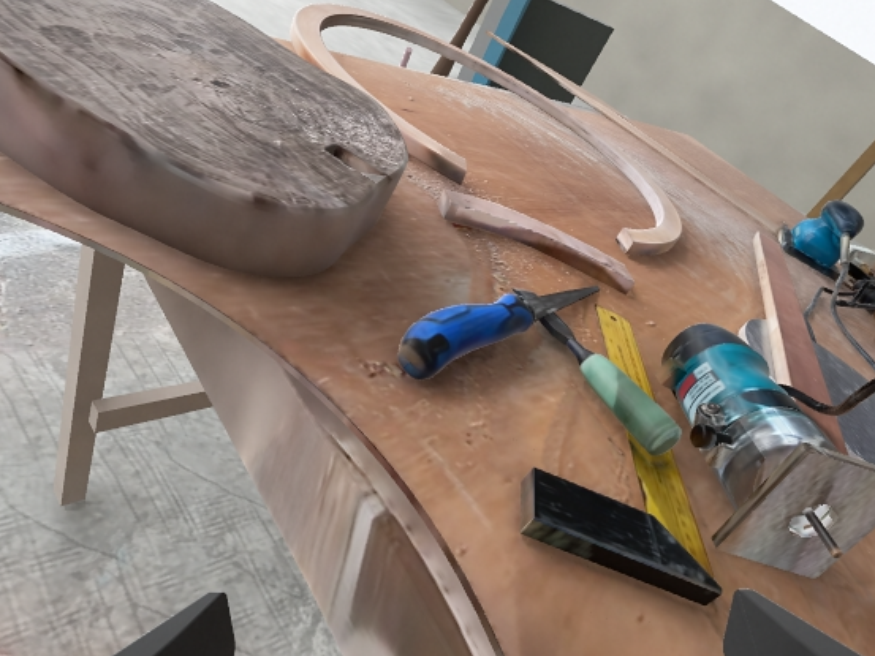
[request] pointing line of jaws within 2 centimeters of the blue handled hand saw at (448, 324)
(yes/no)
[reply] no
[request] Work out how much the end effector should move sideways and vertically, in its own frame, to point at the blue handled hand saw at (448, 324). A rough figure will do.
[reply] In the gripper's frame, pointing the fingers straight at the blue handled hand saw at (448, 324) calls for a shift of 1 centimeter to the left and 4 centimeters down.
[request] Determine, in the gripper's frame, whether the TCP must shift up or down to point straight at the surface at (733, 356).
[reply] In the tool frame, pointing straight at the surface at (733, 356) requires the gripper to move down.
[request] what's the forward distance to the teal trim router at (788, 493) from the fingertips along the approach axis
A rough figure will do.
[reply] Close to 22 centimeters.
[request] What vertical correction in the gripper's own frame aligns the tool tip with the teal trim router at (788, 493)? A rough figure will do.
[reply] For the arm to point straight at the teal trim router at (788, 493), its up/down shift in the end effector's frame is 12 centimeters down.
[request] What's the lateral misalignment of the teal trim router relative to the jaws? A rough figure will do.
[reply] 19 centimeters to the right, roughly.
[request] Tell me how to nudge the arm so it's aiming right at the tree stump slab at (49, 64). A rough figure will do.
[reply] I'd say 23 centimeters to the left and 11 centimeters up.
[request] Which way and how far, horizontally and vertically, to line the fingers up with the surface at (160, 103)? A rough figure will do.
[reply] Shift 18 centimeters to the left and 9 centimeters up.
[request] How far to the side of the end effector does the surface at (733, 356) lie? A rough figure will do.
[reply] Approximately 20 centimeters to the right.
